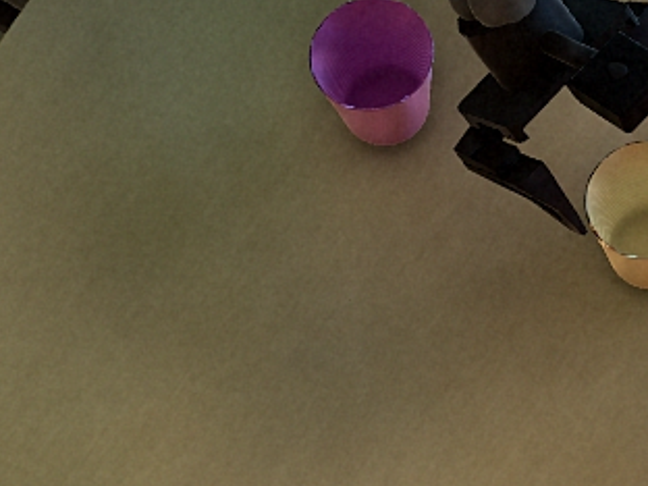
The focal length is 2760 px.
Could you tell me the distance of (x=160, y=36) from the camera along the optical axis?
71.88 inches

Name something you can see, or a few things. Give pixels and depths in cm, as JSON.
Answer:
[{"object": "purple plastic cup", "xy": [393, 92], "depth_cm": 178.5}]

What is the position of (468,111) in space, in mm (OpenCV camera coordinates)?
(84, -76, 1603)

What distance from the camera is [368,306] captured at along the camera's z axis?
173.7cm

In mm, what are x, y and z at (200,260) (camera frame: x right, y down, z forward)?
(-79, 11, 1764)

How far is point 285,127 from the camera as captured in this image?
5.871 feet

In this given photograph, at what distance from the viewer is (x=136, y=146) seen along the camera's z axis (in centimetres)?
179.9

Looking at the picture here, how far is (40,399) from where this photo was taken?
1.75 meters

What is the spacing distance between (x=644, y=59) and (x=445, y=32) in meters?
0.31

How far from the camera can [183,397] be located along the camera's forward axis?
1.73 m

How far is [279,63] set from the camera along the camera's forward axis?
1.81 metres

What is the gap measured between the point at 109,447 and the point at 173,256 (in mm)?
132

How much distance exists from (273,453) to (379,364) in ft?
0.28

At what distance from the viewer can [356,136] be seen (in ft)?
5.84
